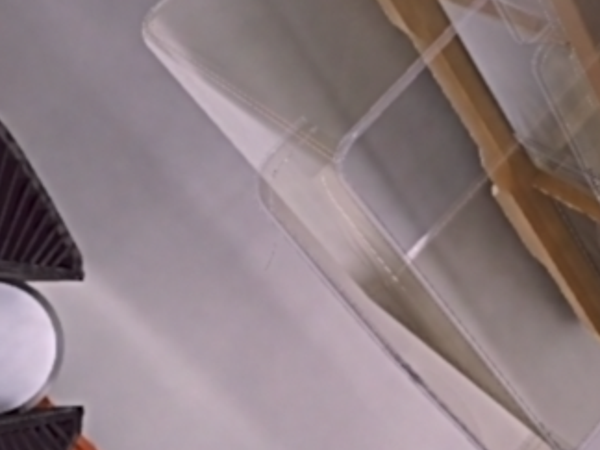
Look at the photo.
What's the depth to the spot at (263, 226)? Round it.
44 cm
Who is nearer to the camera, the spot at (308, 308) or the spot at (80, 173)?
the spot at (80, 173)
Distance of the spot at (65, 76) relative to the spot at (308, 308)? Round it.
15 cm
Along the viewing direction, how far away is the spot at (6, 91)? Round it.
36 cm
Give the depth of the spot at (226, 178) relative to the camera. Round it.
42 cm
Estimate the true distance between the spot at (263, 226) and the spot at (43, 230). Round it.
26 cm
